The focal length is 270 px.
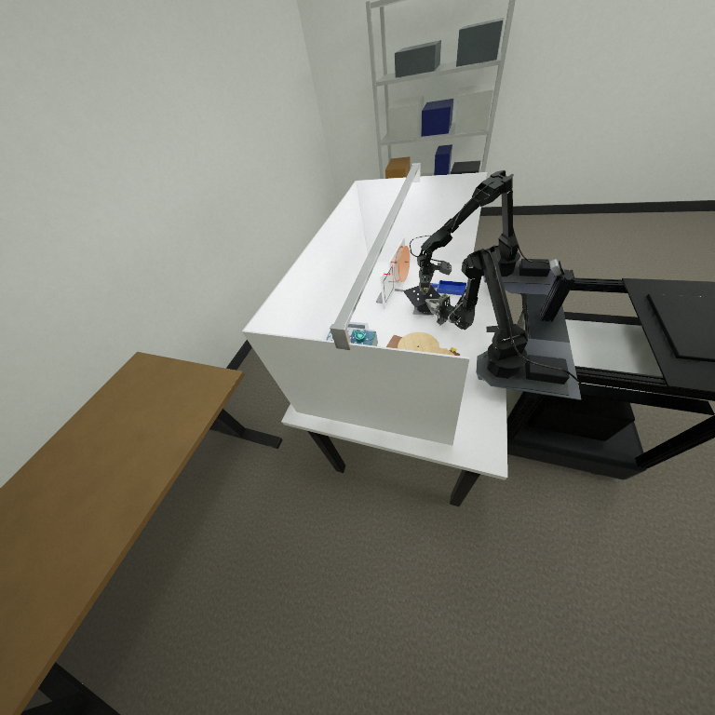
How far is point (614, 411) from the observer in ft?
3.843

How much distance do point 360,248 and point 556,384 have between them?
118.5 cm

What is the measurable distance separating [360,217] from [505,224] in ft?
2.471

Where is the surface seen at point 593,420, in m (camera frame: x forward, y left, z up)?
(1.214, -1.062, -0.283)

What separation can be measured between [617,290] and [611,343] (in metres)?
0.228

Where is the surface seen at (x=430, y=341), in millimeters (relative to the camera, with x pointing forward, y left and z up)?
(1115, -302, 67)

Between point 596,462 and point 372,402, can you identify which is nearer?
point 372,402

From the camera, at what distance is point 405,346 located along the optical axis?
44.02 inches

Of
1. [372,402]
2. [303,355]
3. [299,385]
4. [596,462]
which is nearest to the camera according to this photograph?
[303,355]

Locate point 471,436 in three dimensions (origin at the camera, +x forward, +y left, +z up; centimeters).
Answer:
(94.5, -39.9, -27.6)

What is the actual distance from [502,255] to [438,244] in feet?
1.211

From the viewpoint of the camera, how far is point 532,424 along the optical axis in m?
1.384

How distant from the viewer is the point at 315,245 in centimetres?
108.6

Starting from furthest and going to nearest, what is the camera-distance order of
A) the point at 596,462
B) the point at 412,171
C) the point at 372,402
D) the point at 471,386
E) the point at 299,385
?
the point at 596,462
the point at 412,171
the point at 471,386
the point at 299,385
the point at 372,402

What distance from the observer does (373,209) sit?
1.485 metres

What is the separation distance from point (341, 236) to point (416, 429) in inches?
37.56

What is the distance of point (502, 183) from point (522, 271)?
43.1 cm

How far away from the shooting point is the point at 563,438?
4.467 ft

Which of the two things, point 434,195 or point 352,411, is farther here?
point 434,195

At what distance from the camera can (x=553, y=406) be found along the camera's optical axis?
4.036 feet

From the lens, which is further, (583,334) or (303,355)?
(583,334)

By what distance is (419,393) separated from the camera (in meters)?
0.754

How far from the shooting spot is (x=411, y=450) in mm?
948
